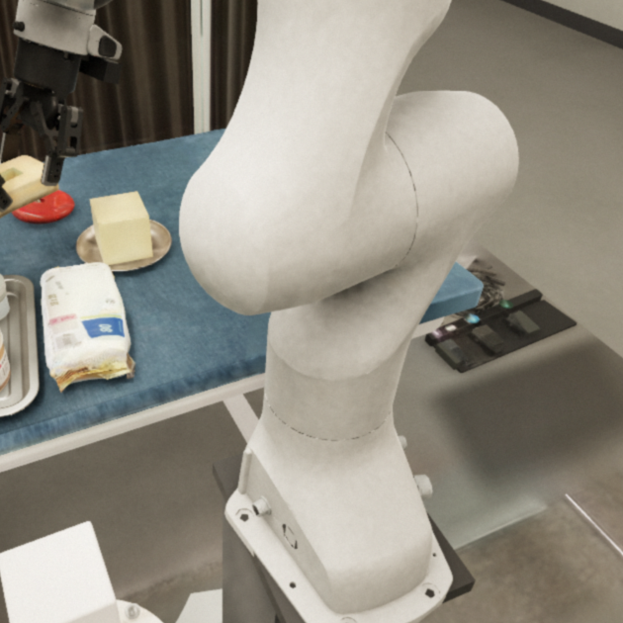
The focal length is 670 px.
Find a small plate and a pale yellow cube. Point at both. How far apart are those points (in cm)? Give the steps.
Small plate: pixel (157, 231), depth ≈ 101.8 cm
Pale yellow cube: pixel (117, 224), depth ≈ 92.4 cm
Gap in the image plane ≈ 4.4 cm
Depth gap = 101.8 - 92.4 = 9.4 cm
Straight-line distance = √(gap in the image plane² + depth gap²) = √(4.4² + 9.4²) = 10.4 cm
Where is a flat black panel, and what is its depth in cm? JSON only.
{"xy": [497, 335], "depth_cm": 196.7}
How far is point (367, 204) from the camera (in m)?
0.39
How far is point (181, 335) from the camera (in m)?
0.85
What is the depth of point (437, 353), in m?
1.91
